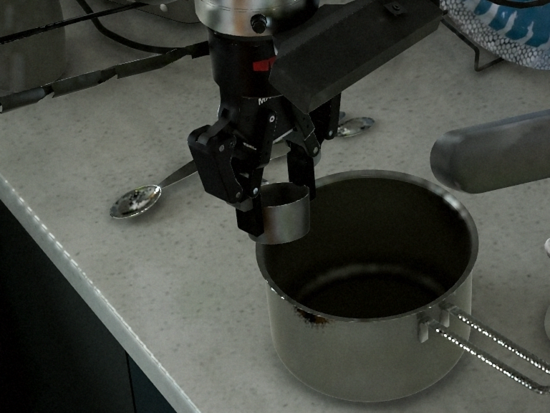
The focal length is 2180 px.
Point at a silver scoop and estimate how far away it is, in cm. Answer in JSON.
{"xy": [284, 219], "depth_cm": 161.4}
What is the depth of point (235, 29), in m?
1.504
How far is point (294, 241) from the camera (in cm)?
174.8
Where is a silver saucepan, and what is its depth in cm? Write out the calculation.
Pixel: (372, 291)
Opposite edges: (397, 171), (406, 396)
Size in the image = sqrt((406 - 397)^2 + (396 - 171)^2) = 225 px
Actual size ≈ 18.2 cm
Depth = focal length * actual size / size in the image = 2180 * 18.2 / 225 = 176.3 cm
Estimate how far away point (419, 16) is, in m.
1.523
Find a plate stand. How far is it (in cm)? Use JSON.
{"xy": [477, 61], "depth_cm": 197.2}
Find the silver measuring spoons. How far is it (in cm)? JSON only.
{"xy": [146, 195], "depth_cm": 188.2}
